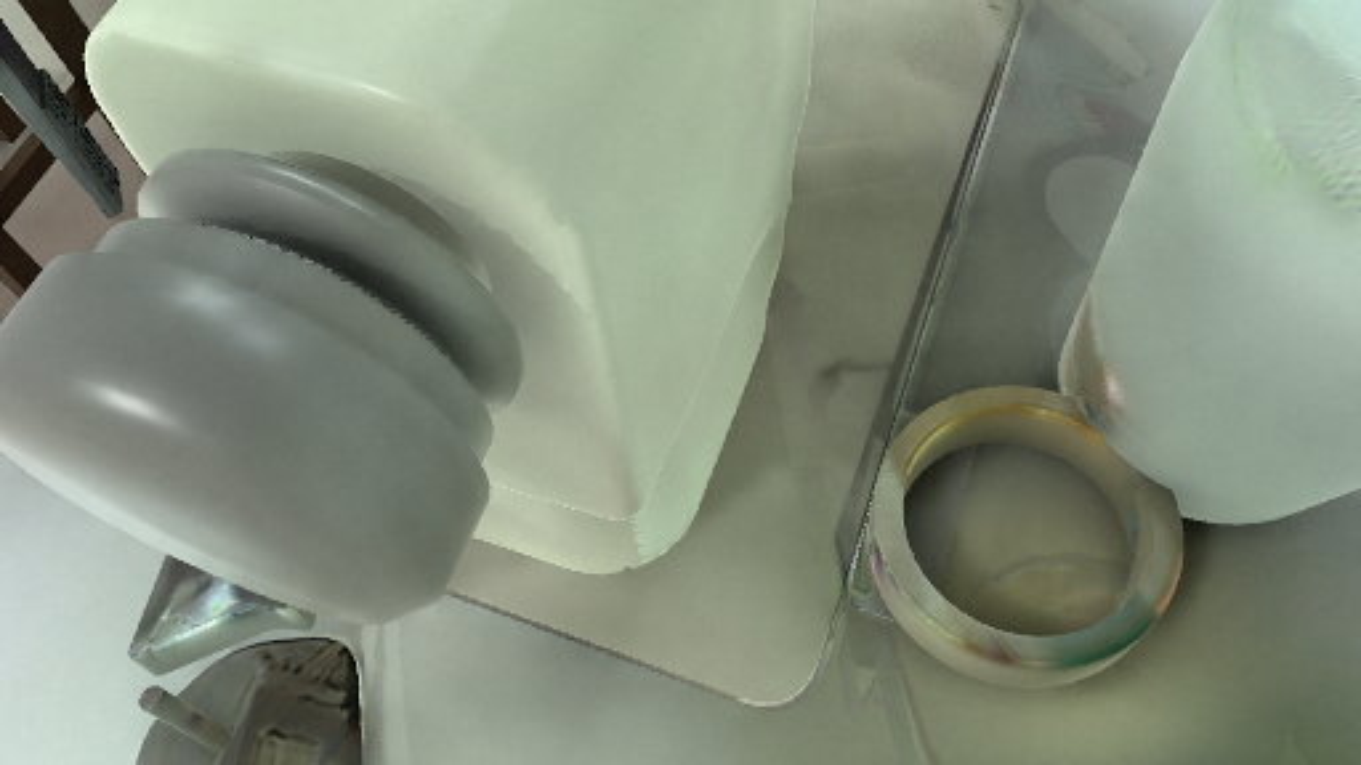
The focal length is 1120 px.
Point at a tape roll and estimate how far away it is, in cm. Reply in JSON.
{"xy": [931, 612], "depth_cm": 32.5}
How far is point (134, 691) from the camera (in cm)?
35.2
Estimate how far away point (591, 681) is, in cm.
34.5
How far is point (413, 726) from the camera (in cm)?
34.2
